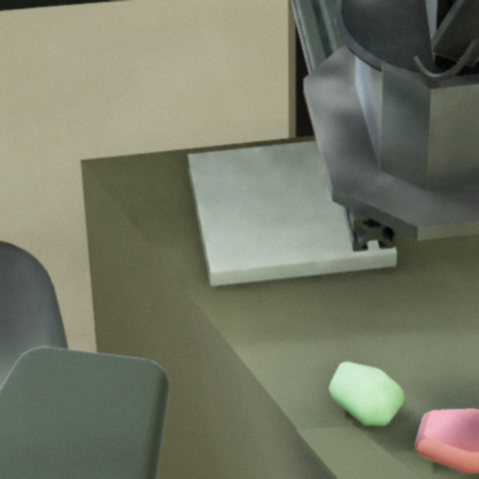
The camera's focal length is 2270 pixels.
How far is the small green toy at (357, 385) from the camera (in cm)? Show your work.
True span ≈ 4.2 cm
Opposite edges: (337, 368), (394, 415)
Span in pixels = √((394 − 337)² + (415 − 368)²) = 74 px
Depth = focal length × true span / span in pixels = 2270 × 4.2 / 74 = 128.8 cm
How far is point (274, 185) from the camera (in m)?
1.368
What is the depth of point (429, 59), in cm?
101.6
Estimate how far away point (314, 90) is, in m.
1.099
